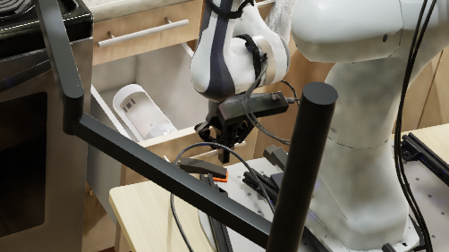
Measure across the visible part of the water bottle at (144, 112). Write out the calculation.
Real span ≈ 7.9 cm
Edges: (127, 126), (155, 105)
Apparent span = sqrt((155 - 127)^2 + (126 - 105)^2) = 35 px
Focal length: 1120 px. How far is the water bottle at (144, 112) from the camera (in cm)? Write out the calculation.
Distance from the camera = focal length * real span / apparent span = 1120 * 7.9 / 35 = 252.8 cm
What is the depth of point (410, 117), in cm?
265.2
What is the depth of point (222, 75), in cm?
190.1
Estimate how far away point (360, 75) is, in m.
1.564
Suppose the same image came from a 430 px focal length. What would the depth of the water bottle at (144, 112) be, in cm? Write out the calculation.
Distance from the camera = focal length * real span / apparent span = 430 * 7.9 / 35 = 97.1 cm
